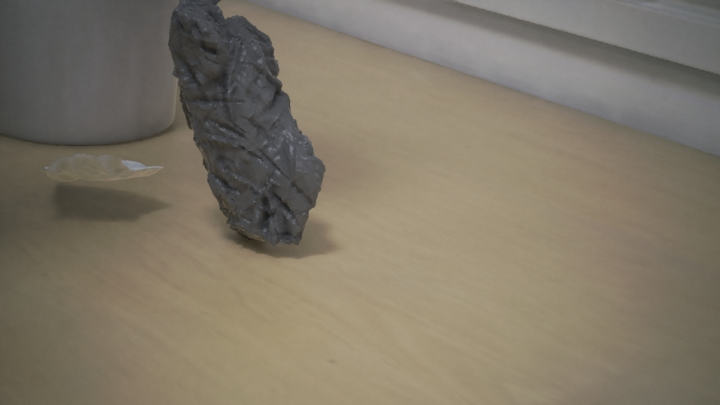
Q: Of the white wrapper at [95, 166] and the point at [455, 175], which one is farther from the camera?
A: The point at [455, 175].
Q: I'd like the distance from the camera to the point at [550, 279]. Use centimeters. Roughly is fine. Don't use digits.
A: One hundred one centimetres.
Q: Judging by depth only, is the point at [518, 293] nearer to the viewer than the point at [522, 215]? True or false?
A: True.
